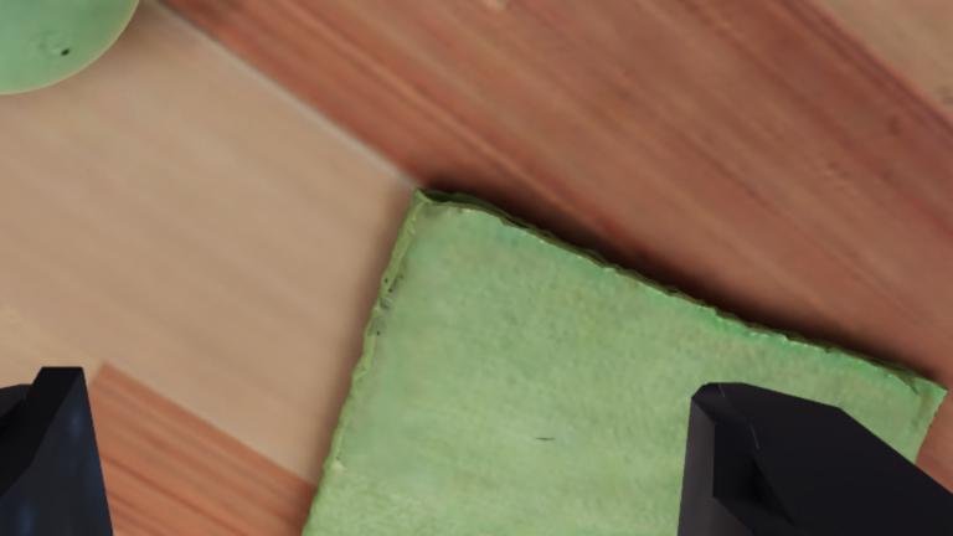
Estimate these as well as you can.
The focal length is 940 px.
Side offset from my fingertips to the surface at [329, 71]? Compared with the fingertips, the surface at [329, 71] sits off to the side by 1.5 cm left.
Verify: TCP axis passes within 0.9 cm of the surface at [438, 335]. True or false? False.
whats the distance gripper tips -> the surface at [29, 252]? The straight-line distance between the gripper tips and the surface at [29, 252] is 10.2 cm.
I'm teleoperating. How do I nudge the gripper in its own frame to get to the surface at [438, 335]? The TCP reaches the surface at [438, 335] after a tool-frame translation of 0.1 cm right, 2.0 cm down and 6.8 cm forward.
